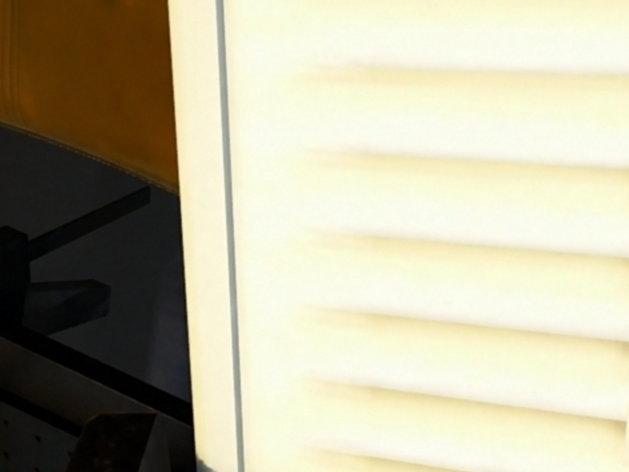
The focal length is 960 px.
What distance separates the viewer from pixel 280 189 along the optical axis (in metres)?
0.074

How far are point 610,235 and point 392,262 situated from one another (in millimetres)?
16

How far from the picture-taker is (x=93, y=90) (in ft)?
1.908

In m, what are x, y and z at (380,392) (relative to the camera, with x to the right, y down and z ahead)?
(0.005, 0.013, 0.077)

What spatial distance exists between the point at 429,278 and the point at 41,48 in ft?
1.855

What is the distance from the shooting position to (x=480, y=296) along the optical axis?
70mm

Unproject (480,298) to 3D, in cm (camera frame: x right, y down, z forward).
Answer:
(1.2, 0.5, 7.0)

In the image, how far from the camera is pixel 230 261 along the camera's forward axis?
0.253 feet

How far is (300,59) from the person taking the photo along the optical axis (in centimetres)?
7.1

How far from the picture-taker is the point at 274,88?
0.072 m

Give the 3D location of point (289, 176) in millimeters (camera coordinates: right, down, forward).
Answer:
(-2, -5, 74)

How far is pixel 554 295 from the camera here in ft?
0.221

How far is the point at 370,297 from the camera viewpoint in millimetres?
74

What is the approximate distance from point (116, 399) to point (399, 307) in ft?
1.715

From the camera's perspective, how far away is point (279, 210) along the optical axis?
0.075m
